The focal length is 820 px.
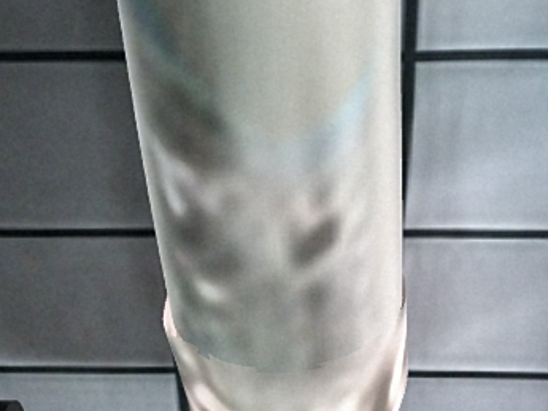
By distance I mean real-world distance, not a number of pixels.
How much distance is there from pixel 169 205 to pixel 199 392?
3.9 cm

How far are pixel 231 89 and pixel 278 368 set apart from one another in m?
0.048

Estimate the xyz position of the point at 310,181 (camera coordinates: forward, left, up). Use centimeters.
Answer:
(11.6, -0.5, 0.3)

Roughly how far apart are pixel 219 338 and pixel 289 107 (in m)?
0.043

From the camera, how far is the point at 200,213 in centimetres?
12.1

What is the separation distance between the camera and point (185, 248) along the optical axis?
0.416ft

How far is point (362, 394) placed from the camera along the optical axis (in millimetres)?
140

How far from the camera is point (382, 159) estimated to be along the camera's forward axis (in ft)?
0.402

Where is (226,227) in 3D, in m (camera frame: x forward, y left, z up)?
(0.120, 0.007, -0.003)

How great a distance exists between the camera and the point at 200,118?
0.112 meters

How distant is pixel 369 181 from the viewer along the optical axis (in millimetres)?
121

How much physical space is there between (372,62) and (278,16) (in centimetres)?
1.7

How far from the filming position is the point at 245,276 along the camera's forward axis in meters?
0.124

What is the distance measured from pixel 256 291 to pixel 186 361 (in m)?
0.026

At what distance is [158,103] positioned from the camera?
0.381 feet

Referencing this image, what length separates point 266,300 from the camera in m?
0.125

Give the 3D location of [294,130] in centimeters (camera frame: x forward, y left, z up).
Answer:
(11.2, -0.3, 1.0)

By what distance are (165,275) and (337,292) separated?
3.1 centimetres
